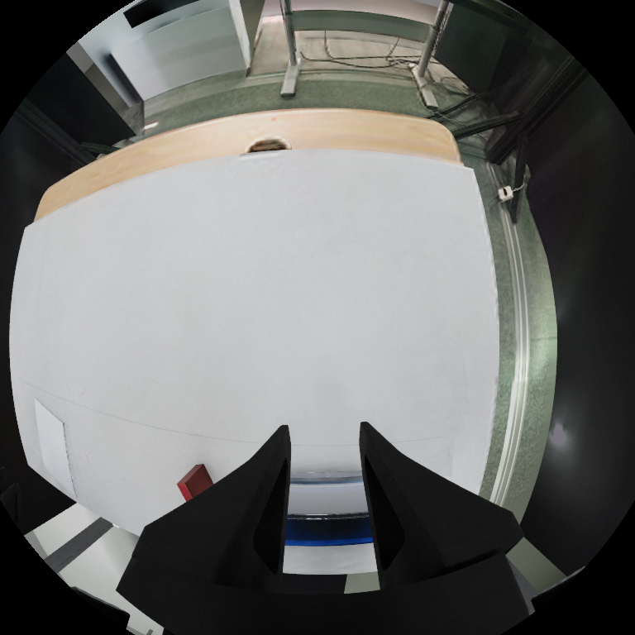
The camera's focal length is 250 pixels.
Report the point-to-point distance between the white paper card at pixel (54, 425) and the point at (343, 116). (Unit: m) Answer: Approximately 0.615 m.
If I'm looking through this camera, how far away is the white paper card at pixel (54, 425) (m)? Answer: Approximately 0.207 m.
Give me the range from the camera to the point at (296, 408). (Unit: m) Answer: Approximately 0.213 m.
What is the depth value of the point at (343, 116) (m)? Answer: Approximately 0.258 m.
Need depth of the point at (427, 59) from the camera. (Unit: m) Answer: Approximately 0.736 m.
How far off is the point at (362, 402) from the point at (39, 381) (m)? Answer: Approximately 0.486 m.
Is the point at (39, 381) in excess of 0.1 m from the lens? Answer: Yes.
